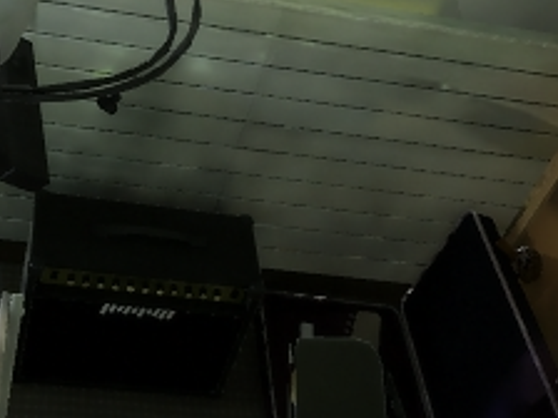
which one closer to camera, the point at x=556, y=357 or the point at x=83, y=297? The point at x=83, y=297
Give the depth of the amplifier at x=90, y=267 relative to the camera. 5.9 feet
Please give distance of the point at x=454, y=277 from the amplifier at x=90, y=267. 2.9 feet
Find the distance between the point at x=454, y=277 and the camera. 7.3 feet
